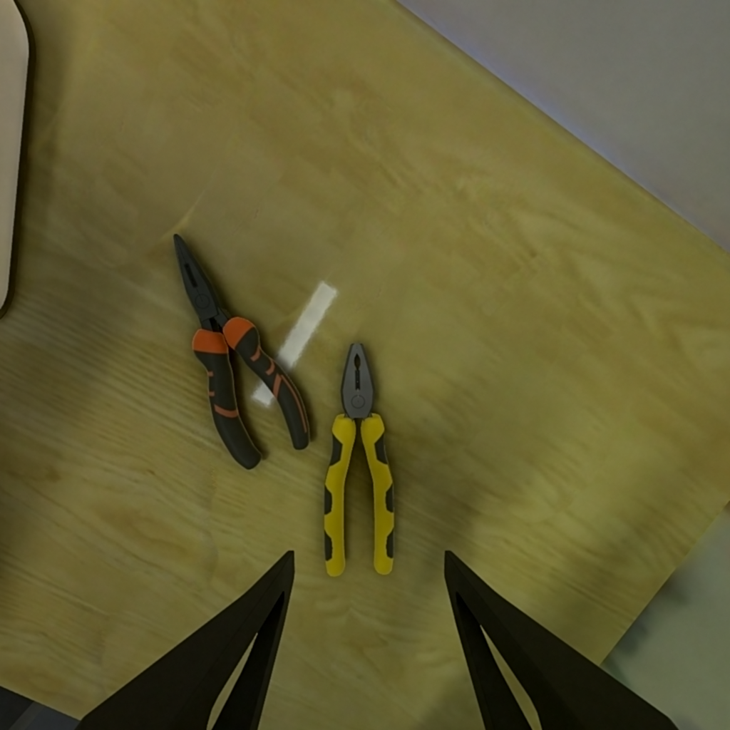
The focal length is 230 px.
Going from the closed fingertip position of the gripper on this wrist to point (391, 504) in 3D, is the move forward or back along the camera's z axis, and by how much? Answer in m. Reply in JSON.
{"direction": "forward", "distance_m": 0.057}

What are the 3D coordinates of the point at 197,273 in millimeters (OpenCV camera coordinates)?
(-110, -60, 153)

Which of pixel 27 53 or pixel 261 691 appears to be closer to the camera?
pixel 261 691

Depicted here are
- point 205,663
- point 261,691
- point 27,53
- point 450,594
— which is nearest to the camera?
point 205,663

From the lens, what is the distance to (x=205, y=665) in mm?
57

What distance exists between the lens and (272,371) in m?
0.159

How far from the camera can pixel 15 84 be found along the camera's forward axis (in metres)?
0.143

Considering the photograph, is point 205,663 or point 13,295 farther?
point 13,295

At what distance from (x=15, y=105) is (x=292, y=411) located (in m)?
0.255

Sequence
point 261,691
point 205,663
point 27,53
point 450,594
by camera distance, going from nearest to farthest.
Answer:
point 205,663 → point 261,691 → point 450,594 → point 27,53

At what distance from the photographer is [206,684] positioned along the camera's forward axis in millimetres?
55

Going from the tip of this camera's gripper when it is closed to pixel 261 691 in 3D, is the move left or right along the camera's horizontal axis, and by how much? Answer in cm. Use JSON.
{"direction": "left", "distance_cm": 3.8}

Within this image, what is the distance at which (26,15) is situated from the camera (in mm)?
146

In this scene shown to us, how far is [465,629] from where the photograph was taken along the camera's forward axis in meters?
0.093

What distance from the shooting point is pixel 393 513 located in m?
0.174

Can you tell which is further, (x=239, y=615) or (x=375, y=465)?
(x=375, y=465)

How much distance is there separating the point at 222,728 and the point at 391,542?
0.121 metres

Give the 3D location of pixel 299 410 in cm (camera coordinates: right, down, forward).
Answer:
(-4.5, 3.1, 16.3)

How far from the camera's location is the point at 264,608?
8.3cm

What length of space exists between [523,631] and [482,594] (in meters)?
0.017

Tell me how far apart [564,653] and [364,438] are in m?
0.121

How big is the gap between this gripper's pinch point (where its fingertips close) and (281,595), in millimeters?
41

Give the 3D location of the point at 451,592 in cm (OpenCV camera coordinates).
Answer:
(3.9, 10.2, 10.6)

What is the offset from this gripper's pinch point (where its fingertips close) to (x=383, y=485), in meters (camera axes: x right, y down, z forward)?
(0.011, -0.011, 0.053)

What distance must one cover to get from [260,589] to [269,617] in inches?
0.96

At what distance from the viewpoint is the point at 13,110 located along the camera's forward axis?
14.4cm

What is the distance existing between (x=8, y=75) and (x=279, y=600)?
1.071ft
